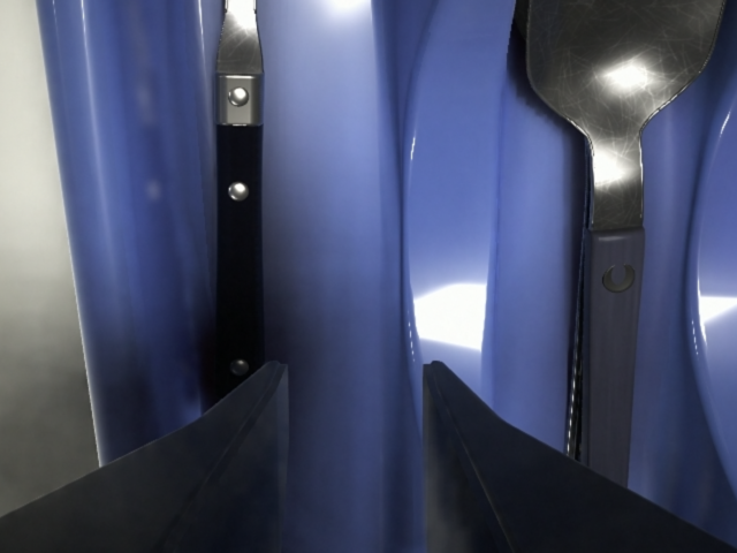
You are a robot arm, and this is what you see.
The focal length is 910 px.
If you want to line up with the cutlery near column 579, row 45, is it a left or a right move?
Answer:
right
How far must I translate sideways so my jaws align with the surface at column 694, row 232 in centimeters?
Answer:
7.7 centimeters right
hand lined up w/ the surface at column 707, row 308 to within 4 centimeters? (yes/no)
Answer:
no
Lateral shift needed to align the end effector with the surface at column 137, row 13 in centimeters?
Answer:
3.9 centimeters left
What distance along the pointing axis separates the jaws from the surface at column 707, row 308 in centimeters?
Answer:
8.8 centimeters
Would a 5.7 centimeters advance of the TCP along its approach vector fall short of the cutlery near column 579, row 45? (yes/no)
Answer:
yes
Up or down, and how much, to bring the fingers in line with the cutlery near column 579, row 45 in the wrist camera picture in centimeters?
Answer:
5.6 centimeters up
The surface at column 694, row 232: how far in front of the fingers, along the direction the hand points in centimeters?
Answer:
8.8 centimeters
